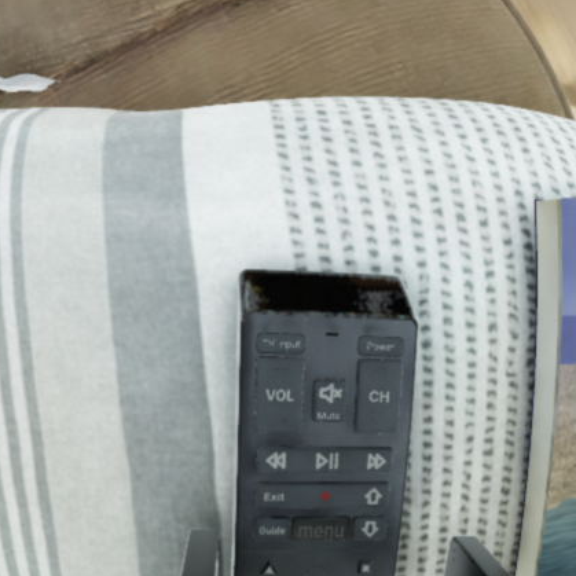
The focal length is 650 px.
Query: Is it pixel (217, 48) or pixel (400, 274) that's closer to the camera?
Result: pixel (400, 274)
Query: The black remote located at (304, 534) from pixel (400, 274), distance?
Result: approximately 3 inches
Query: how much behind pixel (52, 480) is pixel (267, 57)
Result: approximately 6 inches
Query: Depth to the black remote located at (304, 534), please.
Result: approximately 6 inches
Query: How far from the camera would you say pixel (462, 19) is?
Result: approximately 13 inches
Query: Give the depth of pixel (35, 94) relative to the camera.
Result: approximately 12 inches
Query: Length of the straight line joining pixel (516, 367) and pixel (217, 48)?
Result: approximately 9 inches
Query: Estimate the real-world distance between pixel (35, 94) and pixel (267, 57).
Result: approximately 5 inches
